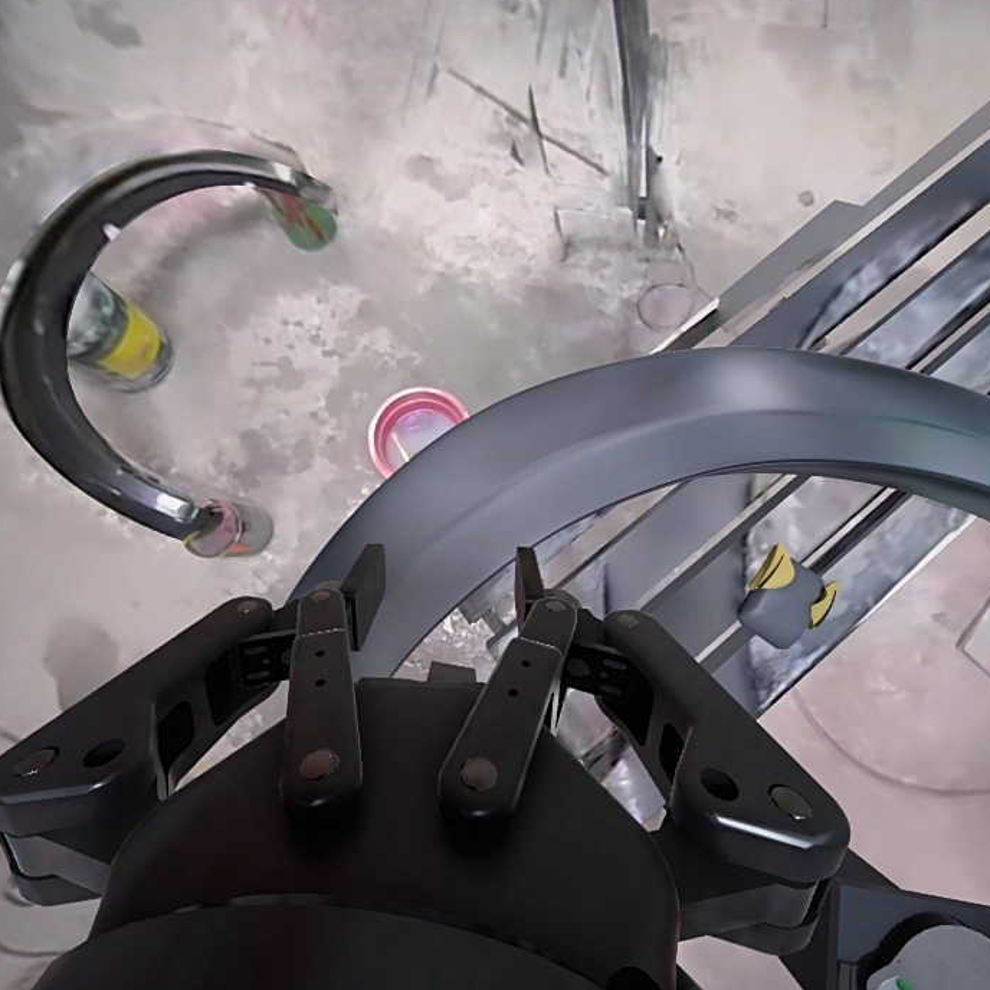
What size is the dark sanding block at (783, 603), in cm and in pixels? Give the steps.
Physical span ≈ 7.6 cm
Edge pixels: (761, 637), (808, 568)
Apparent span = √((808 − 761)² + (637 − 568)²) = 83 px
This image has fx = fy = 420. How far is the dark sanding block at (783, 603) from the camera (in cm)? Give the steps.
Depth = focal length × physical span / apparent span = 420 × 7.6 / 83 = 38.5 cm
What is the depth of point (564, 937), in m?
0.053
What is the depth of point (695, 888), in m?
0.064
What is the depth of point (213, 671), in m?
0.111
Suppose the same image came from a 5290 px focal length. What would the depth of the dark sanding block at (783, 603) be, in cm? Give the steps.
Depth = focal length × physical span / apparent span = 5290 × 7.6 / 83 = 484.4 cm
